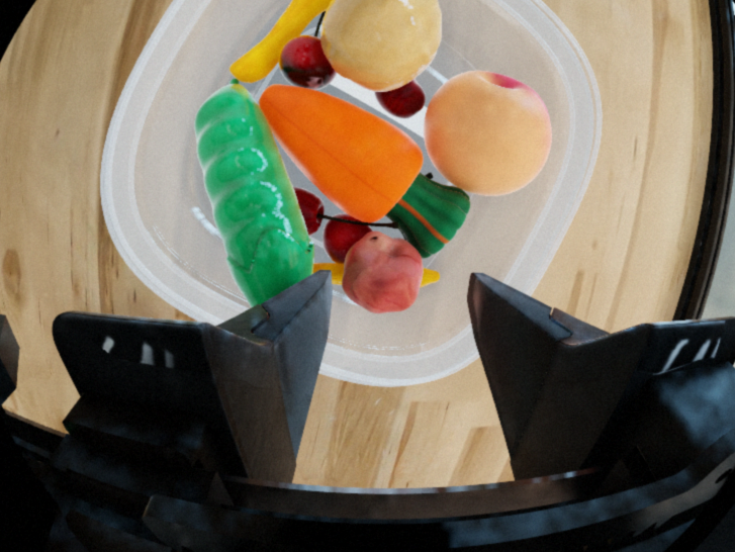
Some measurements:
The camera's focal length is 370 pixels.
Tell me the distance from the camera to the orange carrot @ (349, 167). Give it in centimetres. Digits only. 12.5
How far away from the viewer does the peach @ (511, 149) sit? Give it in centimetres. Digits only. 11.7
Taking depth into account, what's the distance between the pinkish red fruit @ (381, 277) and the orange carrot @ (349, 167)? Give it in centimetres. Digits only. 4.0
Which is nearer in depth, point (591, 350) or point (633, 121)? point (591, 350)
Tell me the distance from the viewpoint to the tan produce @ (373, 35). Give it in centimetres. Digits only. 10.4
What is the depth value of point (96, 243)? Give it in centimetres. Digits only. 15.0
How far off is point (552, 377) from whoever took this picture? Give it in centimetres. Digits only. 6.3
